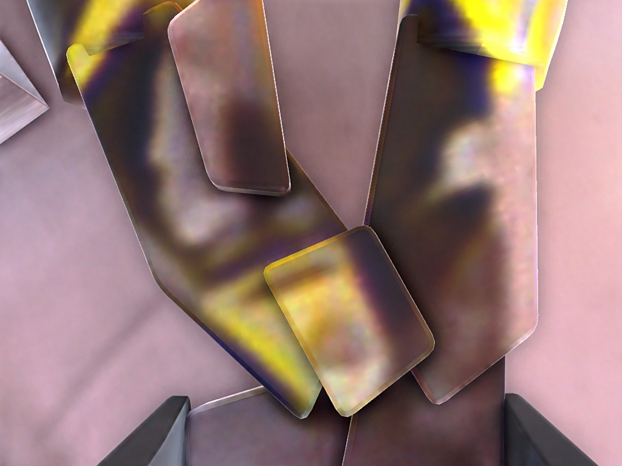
Operator: Please give distance of point (42, 382) from point (70, 23). (in inches) No need to be exact.
Robot: The vector from point (42, 382) to point (70, 23) has a length of 3 inches.
Operator: What is the distance between the camera and point (226, 114), in inches? No need to be exact.
Robot: The depth of point (226, 114) is 4 inches.
Operator: Camera-to-point (42, 382) range, in inches? No need to be exact.
Robot: The depth of point (42, 382) is 6 inches.
Operator: What's the distance to point (482, 362) from the camera position, in inches? No need to be exact.
Robot: In camera coordinates, point (482, 362) has a depth of 4 inches.
Operator: Please tell me the depth of point (605, 196) as seen from the camera. (in inches) No need to be exact.
Robot: Along the camera's viewing axis, point (605, 196) is 6 inches out.
Operator: What's the depth to point (283, 77), in inches? No need to be exact.
Robot: In camera coordinates, point (283, 77) has a depth of 6 inches.
Operator: How far apart are point (605, 196) and point (226, 114) in real space, point to point, in inches? No need to be exact.
Robot: As the crow flies, point (605, 196) to point (226, 114) is 3 inches.
